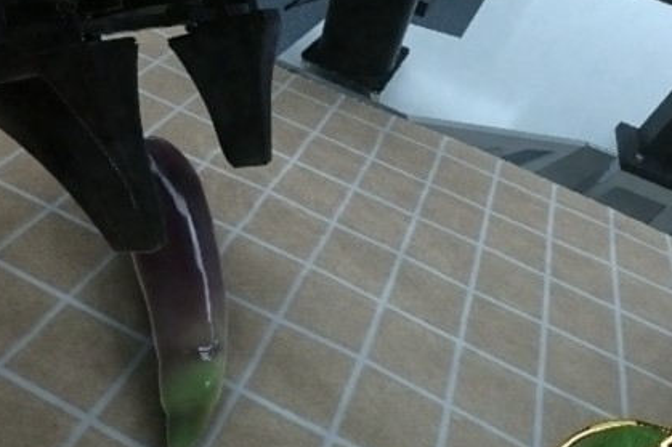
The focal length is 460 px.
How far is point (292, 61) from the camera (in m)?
0.429
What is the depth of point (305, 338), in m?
0.237
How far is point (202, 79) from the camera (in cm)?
22.6
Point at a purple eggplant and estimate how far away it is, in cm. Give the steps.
Pixel: (188, 271)
Opposite edges: (153, 136), (208, 422)
Size in pixels = √((208 − 153)² + (422 − 136)²) = 291 px
Real size ≈ 14.7 cm
Depth = focal length × real size ÷ size in pixels = 460 × 14.7 ÷ 291 = 23.2 cm
